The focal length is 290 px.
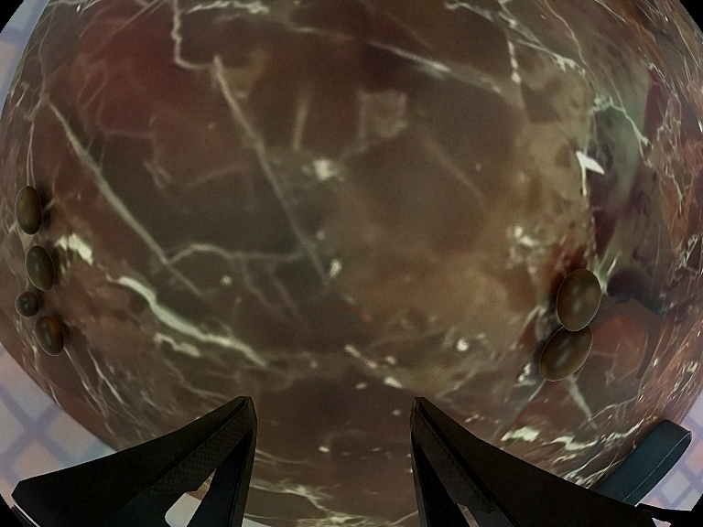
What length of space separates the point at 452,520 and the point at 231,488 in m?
0.066

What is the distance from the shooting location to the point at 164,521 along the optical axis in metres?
0.032

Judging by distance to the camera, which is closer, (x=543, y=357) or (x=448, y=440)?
(x=448, y=440)

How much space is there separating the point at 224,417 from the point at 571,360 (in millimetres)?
182

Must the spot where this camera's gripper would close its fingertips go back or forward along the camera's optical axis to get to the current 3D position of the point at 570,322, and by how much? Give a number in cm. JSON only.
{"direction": "forward", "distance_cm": 4.0}

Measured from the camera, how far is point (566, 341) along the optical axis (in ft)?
0.447

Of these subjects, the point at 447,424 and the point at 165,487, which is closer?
the point at 165,487

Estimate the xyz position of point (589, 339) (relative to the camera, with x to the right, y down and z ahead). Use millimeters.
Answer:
(148, 48, 134)

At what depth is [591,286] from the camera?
12.4 cm

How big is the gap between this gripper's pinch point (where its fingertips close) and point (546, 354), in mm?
137

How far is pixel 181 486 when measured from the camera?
0.125 feet

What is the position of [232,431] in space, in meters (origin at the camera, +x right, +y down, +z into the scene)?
(-0.032, 0.046, 0.065)

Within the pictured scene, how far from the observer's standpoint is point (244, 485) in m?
0.068

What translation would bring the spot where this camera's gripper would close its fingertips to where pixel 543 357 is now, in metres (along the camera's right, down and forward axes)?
(0.125, 0.005, 0.057)

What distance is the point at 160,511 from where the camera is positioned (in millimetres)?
32

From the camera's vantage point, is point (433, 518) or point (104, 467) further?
point (433, 518)

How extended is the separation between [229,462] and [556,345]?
0.580 feet

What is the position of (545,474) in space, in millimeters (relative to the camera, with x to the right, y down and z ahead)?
(36, 39, 35)

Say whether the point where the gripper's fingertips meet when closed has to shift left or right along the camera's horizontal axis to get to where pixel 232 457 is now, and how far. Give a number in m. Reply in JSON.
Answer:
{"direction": "left", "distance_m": 0.031}

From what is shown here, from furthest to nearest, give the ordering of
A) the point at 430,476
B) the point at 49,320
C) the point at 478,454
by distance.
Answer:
the point at 49,320 → the point at 430,476 → the point at 478,454

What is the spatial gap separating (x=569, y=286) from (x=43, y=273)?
1.138 feet

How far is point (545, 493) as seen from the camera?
0.030 metres

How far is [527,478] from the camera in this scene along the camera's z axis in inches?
1.39

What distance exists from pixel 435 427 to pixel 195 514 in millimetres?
76

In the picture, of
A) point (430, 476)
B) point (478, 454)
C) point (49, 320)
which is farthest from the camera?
point (49, 320)

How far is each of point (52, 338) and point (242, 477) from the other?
0.221 m

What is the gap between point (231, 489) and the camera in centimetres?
6.3
